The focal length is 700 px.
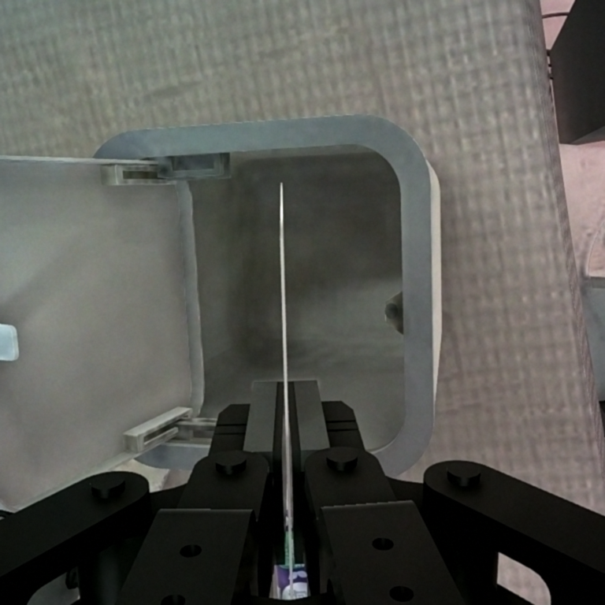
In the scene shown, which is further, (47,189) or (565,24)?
(565,24)

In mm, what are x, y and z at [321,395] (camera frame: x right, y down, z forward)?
(10, 50, 376)

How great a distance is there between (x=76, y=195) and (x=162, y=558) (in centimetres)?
19.7

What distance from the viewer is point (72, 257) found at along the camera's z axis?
25.2 centimetres

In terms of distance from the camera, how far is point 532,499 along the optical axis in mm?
100

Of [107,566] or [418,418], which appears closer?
[107,566]

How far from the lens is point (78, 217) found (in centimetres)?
25.4

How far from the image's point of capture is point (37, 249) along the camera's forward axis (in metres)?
0.24

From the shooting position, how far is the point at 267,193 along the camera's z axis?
0.43 metres

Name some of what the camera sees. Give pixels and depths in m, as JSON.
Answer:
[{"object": "postcard", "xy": [281, 233], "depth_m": 0.124}]

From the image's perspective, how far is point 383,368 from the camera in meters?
0.42

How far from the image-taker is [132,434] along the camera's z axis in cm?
27.7

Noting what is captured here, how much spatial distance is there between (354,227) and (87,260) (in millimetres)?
202

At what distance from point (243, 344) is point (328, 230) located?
9.0 cm

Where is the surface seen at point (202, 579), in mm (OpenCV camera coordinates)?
(-11, 30, 76)

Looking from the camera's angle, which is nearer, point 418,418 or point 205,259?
point 418,418

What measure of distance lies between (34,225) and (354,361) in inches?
9.26

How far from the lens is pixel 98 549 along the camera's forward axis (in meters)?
0.10
